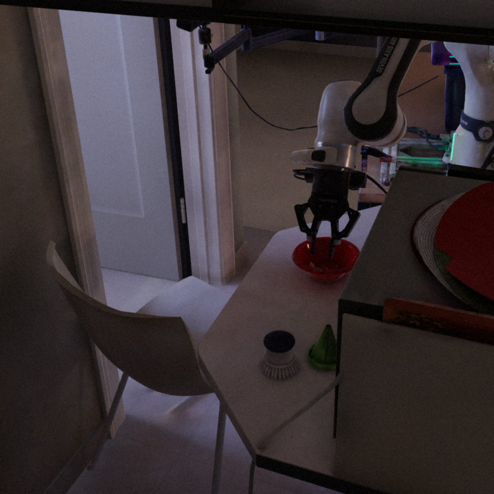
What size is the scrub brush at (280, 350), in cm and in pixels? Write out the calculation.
Real span: about 8.5 cm
Edge pixels: (278, 376), (283, 330)
Apparent span = sqrt((283 - 278)^2 + (376 - 330)^2) = 46 px
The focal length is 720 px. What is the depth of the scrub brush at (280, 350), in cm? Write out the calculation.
Depth = focal length * real span / apparent span = 720 * 8.5 / 46 = 133.0 cm
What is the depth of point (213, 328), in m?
1.46
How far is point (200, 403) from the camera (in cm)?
229.1
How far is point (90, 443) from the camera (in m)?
2.09
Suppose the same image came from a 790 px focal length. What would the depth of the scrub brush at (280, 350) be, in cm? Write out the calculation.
Depth = focal length * real span / apparent span = 790 * 8.5 / 46 = 146.0 cm
